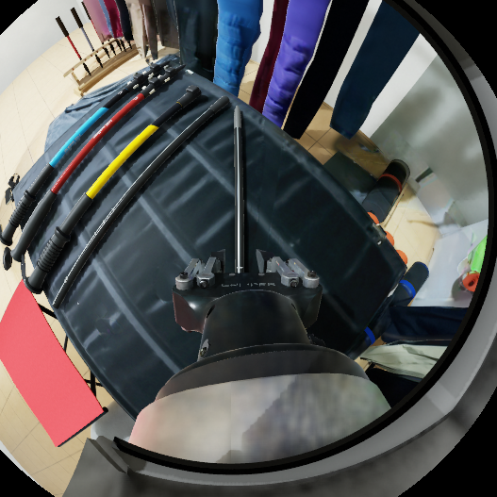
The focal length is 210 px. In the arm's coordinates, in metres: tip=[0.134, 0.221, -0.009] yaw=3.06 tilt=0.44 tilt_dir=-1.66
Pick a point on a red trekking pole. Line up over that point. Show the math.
Red trekking pole: pixel (41, 207)
Where the gripper would land: (238, 256)
Gap right in the picture: about -0.374 m
Gap up in the picture: about 0.086 m
Picture right, in the arm's axes = (cos(yaw), sin(yaw)) = (cos(3.06), sin(3.06)) = (-0.997, 0.082)
Picture up, in the arm's axes = (-sin(yaw), cos(yaw)) = (-0.082, -0.997)
Move = gap right * picture right + gap up * picture up = -0.374 * (-0.997, 0.082) + 0.086 * (-0.082, -0.997) = (0.366, -0.116) m
Target = tip + move = (0.134, 0.221) + (0.366, -0.116) = (0.500, 0.105) m
Length of the move = sqrt(0.366^2 + (-0.116)^2) = 0.384 m
Lined up before the move (within 0.02 m)? 0.384 >= 0.02, so no
